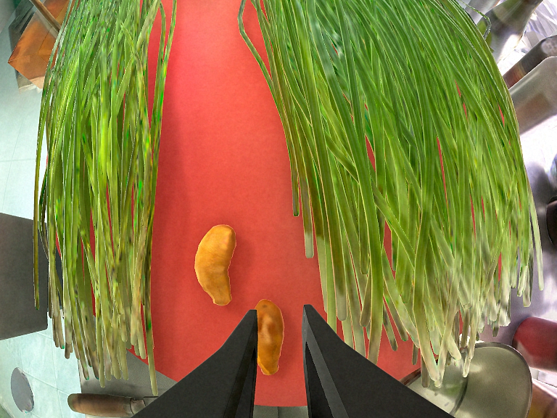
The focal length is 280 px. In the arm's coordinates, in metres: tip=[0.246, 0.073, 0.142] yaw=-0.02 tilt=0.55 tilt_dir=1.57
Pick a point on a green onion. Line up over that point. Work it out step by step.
Green onion: pixel (339, 284)
Going straight down, the gripper lands at: (279, 298)
Offset right in the picture ≈ 0.030 m
Offset up in the picture ≈ 0.012 m
Picture right, in the arm's axes = (cos(yaw), sin(yaw)) = (cos(-0.02), sin(-0.02)) = (1.000, -0.020)
Picture up, in the arm's axes = (-sin(yaw), cos(yaw)) = (0.020, 1.000)
Move = offset right × picture right + offset up × picture up = 0.030 × (1.000, -0.020) + 0.012 × (0.020, 1.000) = (0.030, 0.011) m
Goal = tip + move = (0.246, 0.073) + (0.030, 0.011) = (0.276, 0.084) m
Length of the move = √(0.030² + 0.011²) = 0.032 m
Lined up already (within 0.02 m)? 0.032 ≥ 0.02, so no
